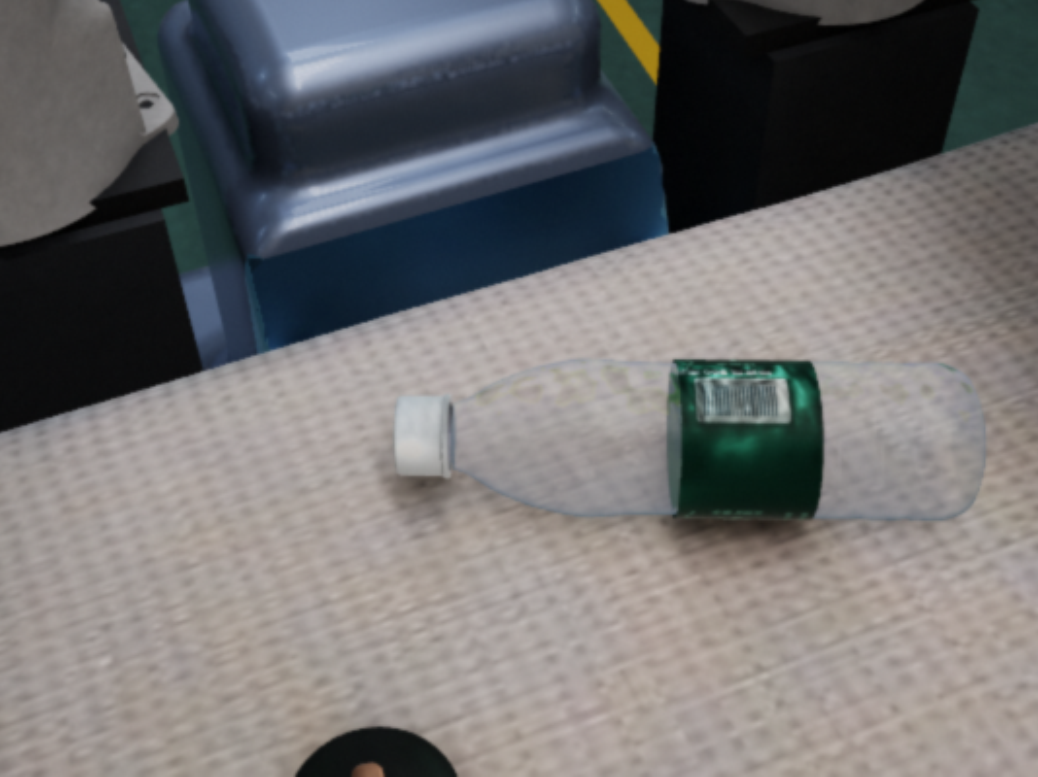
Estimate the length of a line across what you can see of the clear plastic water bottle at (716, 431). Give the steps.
Real size ≈ 6.2 cm
Endpoints: (716, 359), (716, 518)
Apparent size = 518 - 359 = 159 px
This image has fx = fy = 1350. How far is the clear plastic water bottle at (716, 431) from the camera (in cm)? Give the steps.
Distance from the camera = focal length · real size / apparent size = 1350 · 6.2 / 159 = 52.6 cm
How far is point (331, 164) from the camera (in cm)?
77.9
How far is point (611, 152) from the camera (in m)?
0.818
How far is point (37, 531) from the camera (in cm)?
56.1
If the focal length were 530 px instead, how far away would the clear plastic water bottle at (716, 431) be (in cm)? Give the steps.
Distance from the camera = focal length · real size / apparent size = 530 · 6.2 / 159 = 20.7 cm
